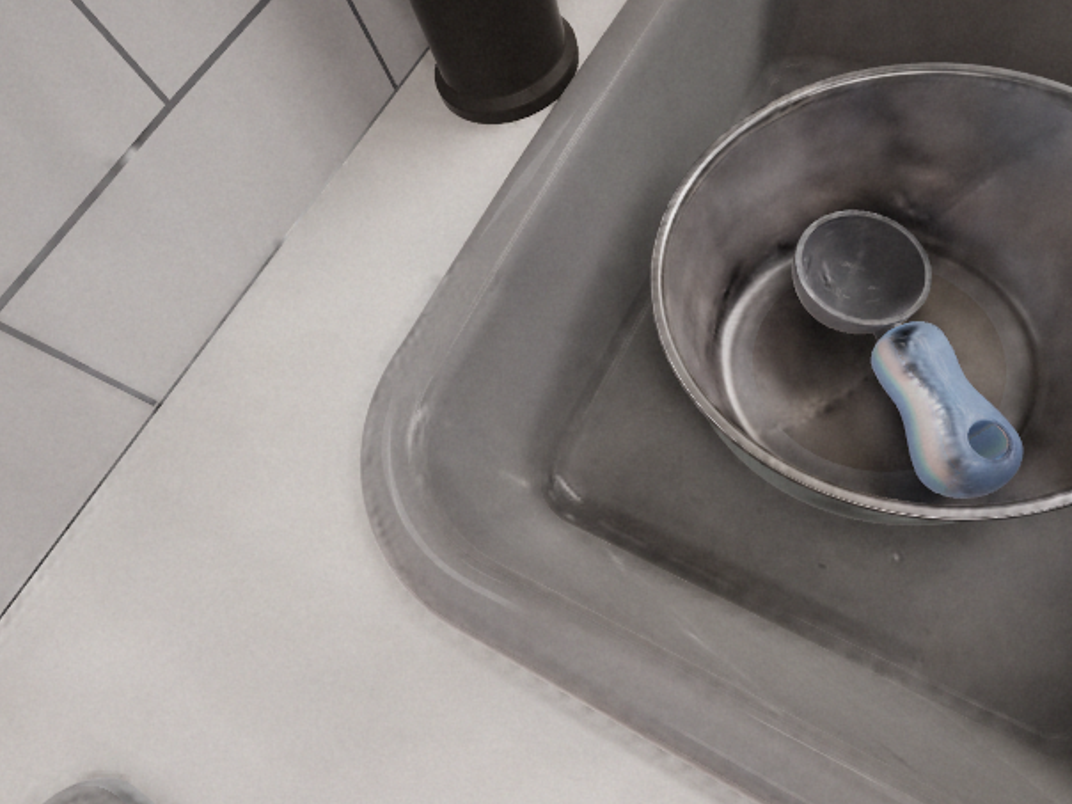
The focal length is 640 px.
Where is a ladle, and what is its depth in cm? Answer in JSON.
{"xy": [859, 275], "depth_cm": 19.0}
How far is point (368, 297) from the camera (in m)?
0.145
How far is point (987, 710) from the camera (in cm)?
14.8
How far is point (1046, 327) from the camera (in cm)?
17.6
